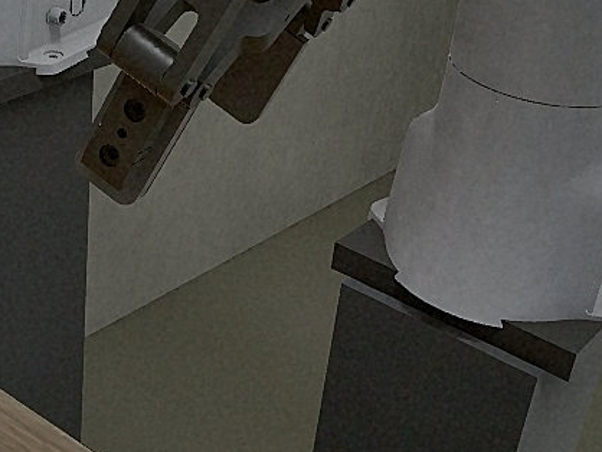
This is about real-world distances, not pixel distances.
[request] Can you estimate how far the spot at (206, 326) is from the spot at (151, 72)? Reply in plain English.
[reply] A straight line from the spot at (151, 72) to the spot at (206, 326) would be 193.0 cm long.
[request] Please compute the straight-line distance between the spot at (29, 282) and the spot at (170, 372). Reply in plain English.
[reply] The distance separating the spot at (29, 282) and the spot at (170, 372) is roughly 101.4 cm.
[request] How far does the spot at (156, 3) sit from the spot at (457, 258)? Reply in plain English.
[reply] From the spot at (457, 258) to the spot at (156, 3) it is 42.7 cm.
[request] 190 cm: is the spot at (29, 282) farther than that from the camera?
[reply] no
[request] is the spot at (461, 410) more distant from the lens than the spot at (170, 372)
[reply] no
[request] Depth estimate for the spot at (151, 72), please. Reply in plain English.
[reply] The distance from the camera to the spot at (151, 72) is 28.2 cm.
